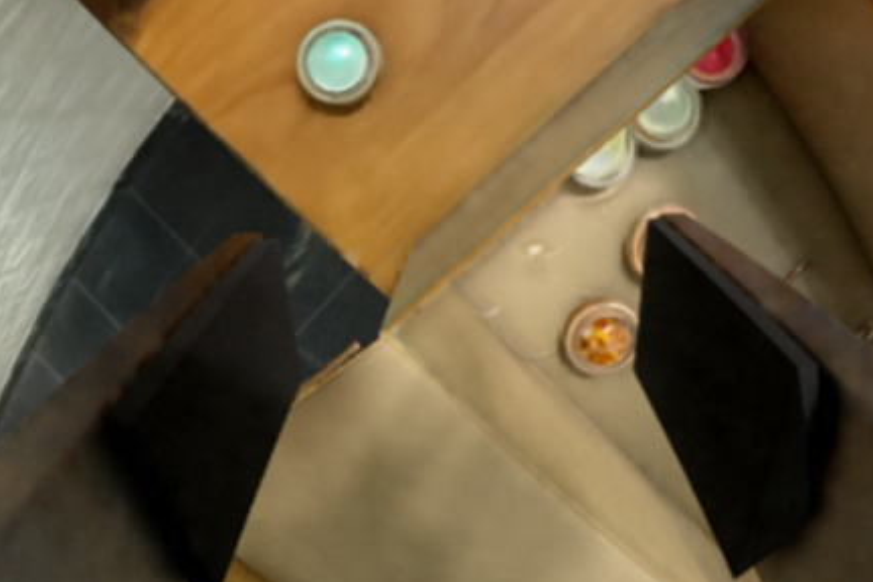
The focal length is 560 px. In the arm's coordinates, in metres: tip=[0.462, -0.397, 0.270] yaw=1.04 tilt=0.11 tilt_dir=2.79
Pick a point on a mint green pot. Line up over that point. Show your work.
Mint green pot: at (340, 63)
Where the gripper would land: (463, 170)
Error right in the image ≈ -0.051 m
Error up in the image ≈ 0.052 m
Image right, in the arm's axes = (cos(yaw), sin(yaw)) = (cos(1.04), sin(1.04)) = (0.506, 0.862)
Image up, in the arm's axes = (-sin(yaw), cos(yaw)) = (-0.862, 0.506)
Move = error right * image right + error up * image up = -0.051 * (0.506, 0.862) + 0.052 * (-0.862, 0.506) = (-0.071, -0.018) m
Target = tip + move = (0.462, -0.397) + (-0.071, -0.018) = (0.391, -0.415) m
Length of the move = sqrt((-0.071)^2 + (-0.018)^2) = 0.073 m
Already lined up (within 0.02 m)? 0.073 >= 0.02, so no
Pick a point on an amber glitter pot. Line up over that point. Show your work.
Amber glitter pot: at (601, 352)
Where the gripper would land: (463, 170)
Error right in the image ≈ 0.063 m
Error up in the image ≈ -0.087 m
Image right, in the arm's axes = (cos(yaw), sin(yaw)) = (cos(1.04), sin(1.04)) = (0.506, 0.862)
Image up, in the arm's axes = (-sin(yaw), cos(yaw)) = (-0.862, 0.506)
Move = error right * image right + error up * image up = 0.063 * (0.506, 0.862) + (-0.087) * (-0.862, 0.506) = (0.107, 0.010) m
Target = tip + move = (0.462, -0.397) + (0.107, 0.010) = (0.569, -0.387) m
Length of the move = sqrt(0.107^2 + 0.010^2) = 0.107 m
Already lined up (within 0.02 m)? 0.107 >= 0.02, so no
